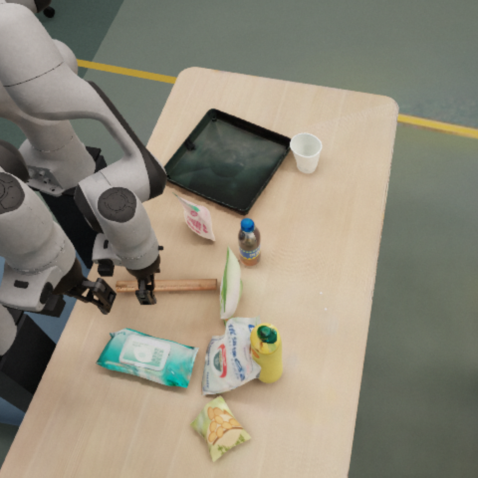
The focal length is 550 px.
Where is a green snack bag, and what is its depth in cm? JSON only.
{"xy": [221, 437], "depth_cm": 113.0}
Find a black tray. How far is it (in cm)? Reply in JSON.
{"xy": [239, 164], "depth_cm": 154.9}
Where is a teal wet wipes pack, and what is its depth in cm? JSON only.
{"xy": [124, 349], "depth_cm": 120.7}
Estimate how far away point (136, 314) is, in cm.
131.1
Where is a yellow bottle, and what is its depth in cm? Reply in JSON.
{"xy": [261, 352], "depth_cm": 106.9}
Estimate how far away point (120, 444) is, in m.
1.155
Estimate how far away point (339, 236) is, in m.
1.434
